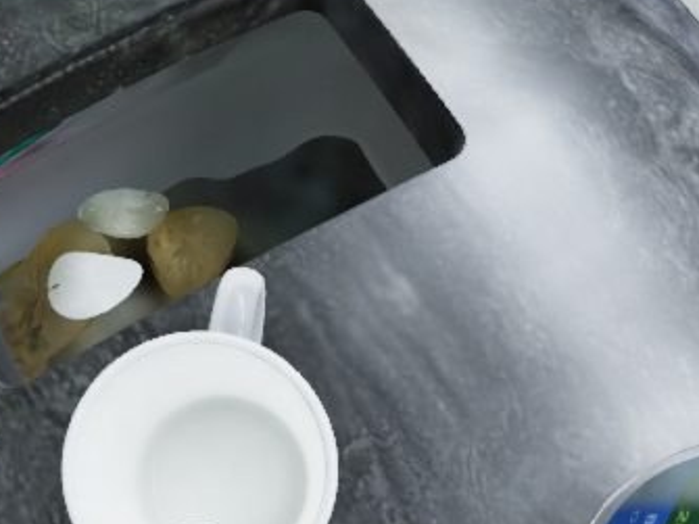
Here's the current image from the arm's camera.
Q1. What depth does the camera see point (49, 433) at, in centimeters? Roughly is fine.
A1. Point (49, 433) sits about 27 centimeters away.

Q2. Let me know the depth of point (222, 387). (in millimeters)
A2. It's roughly 252 millimeters from the lens.

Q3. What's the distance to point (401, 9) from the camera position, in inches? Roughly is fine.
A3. Looks like 14 inches.

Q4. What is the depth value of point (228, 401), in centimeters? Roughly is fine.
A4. Roughly 27 centimeters from the viewpoint.

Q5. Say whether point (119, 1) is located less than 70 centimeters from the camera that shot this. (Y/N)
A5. Y

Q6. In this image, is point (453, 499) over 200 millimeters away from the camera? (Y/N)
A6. Y

